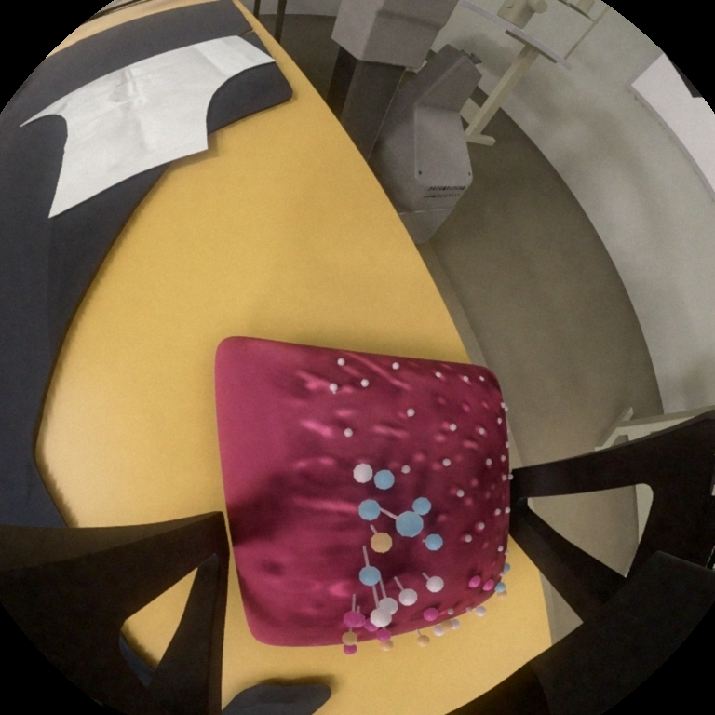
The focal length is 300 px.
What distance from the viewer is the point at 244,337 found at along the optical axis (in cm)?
7.6

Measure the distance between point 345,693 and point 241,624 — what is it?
5.8 centimetres

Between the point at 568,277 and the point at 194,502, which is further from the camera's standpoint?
the point at 568,277

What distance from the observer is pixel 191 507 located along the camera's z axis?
0.250 ft

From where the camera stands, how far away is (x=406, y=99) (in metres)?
0.574

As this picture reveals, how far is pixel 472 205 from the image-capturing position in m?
1.194

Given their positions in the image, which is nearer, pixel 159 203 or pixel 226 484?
pixel 226 484

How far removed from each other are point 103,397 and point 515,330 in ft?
4.009

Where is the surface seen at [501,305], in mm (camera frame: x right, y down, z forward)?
(568, -204, 1074)

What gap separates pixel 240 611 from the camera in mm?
70

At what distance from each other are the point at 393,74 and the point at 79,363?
0.743 metres

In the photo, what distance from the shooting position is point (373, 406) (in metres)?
0.065

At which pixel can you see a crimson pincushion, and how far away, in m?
[317,546], 0.054 m

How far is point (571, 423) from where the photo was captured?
104.5cm

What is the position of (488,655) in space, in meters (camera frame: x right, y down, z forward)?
(0.064, 0.145, 0.082)

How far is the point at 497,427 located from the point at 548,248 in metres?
1.678

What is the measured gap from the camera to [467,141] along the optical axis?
137.6 centimetres

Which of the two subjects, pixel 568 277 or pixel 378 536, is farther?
pixel 568 277
